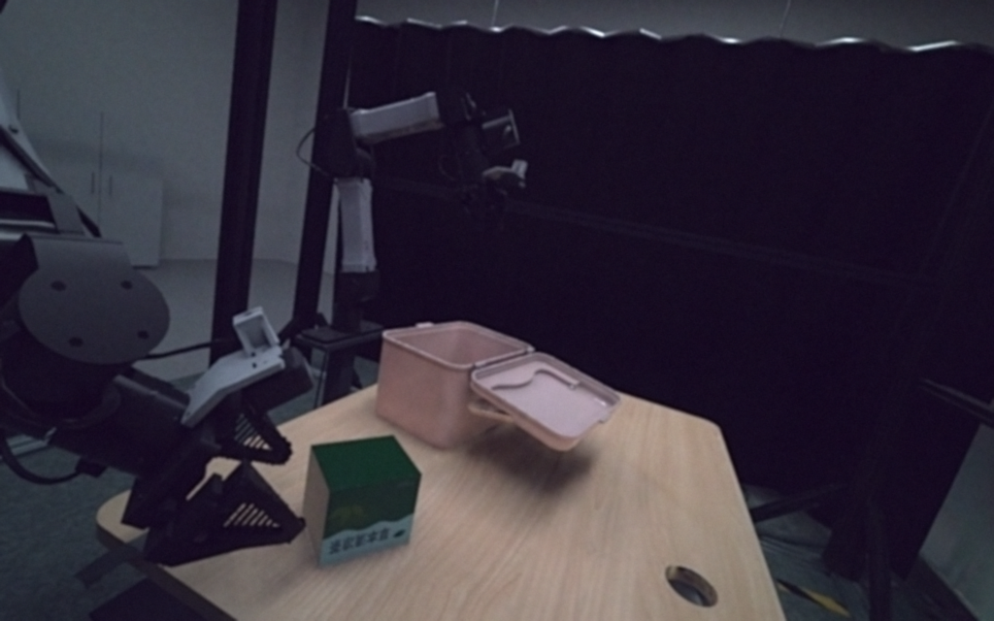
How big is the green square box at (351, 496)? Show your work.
True size ≈ 12.2 cm
Endpoints: (302, 511), (422, 476)
Size in pixels = √((422 − 302)² + (511 − 476)²) = 125 px
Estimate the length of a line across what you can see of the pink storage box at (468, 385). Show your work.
True size ≈ 34.6 cm
Endpoints: (377, 385), (605, 386)
Size in pixels = √((605 − 377)² + (386 − 385)²) = 228 px
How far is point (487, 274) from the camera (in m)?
2.097
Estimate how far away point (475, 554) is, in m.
0.411
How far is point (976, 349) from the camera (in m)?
1.179
